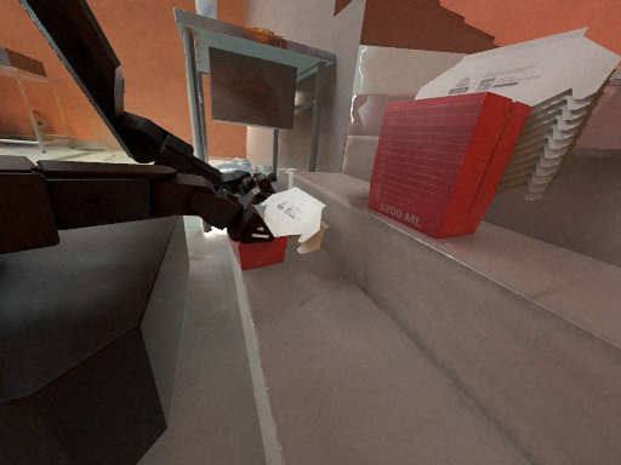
(1) Depth-wise, the point at 455,205 or the stacked cardboard food boxes at 400,135: which comes first?
Solution: Should be the point at 455,205.
(2) How far is the point at 294,220 from where the picture was taken?
Solution: Roughly 0.581 m.
(3) Give me the range from the camera to the point at 398,13.
Solution: The depth is 0.840 m.
(4) The point at 485,68 is how far from the camera?
Solution: Its depth is about 0.401 m.
(5) Where along the depth axis is the point at 468,219, counting from the camera?
Solution: It's 0.369 m away.
(6) I want to know how far the point at 363,33 is from the camera.
Solution: Close to 0.820 m.
(7) depth from camera for the point at 491,151
Solution: Close to 0.320 m.
